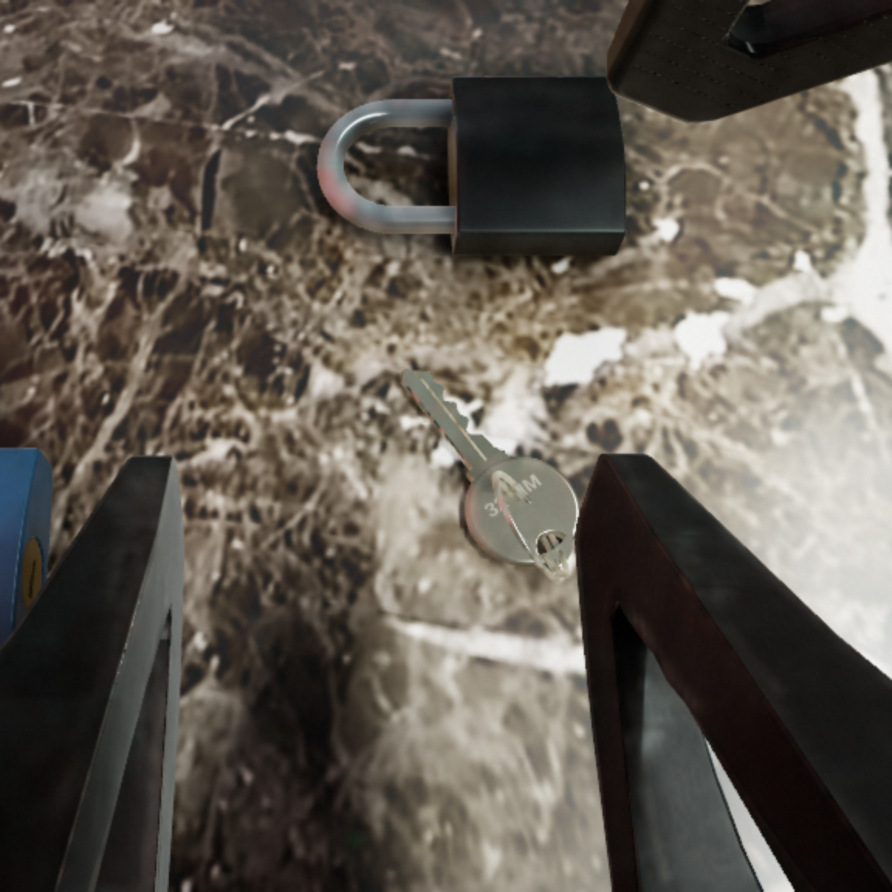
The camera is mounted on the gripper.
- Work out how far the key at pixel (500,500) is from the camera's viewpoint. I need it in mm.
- 148 mm
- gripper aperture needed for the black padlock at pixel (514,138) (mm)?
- 32 mm
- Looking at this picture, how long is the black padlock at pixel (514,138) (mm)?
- 51 mm
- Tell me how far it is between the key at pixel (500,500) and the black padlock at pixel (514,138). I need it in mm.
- 65 mm
